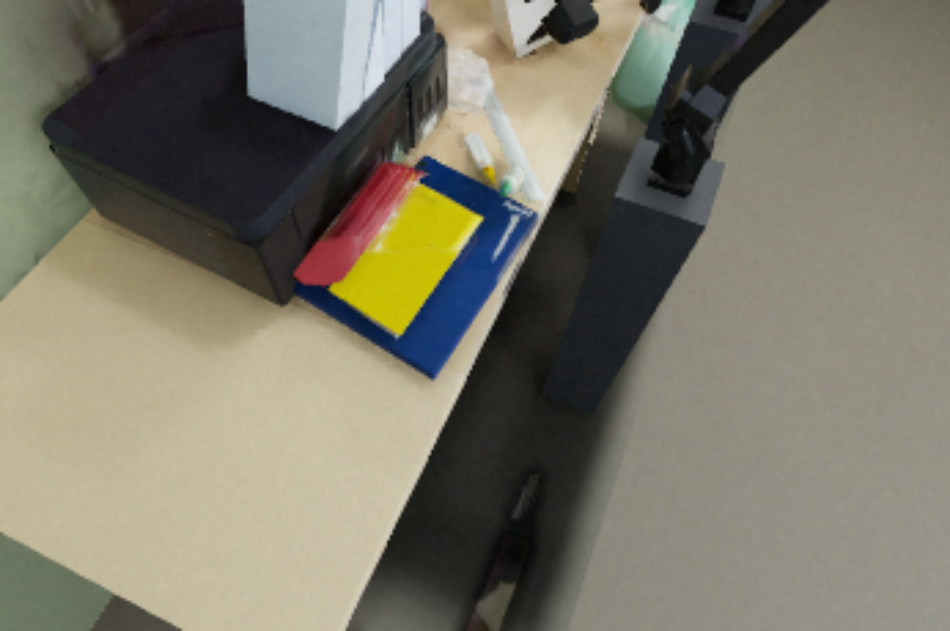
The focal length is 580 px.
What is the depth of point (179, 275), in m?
0.79
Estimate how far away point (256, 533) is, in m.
0.63
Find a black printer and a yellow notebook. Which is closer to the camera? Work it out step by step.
Black printer: at (218, 196), depth ≈ 65.2 cm
Yellow notebook: at (415, 229), depth ≈ 78.2 cm
Comparison: 65.2 < 78.2
Closer: black printer
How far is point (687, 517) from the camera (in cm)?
138.8
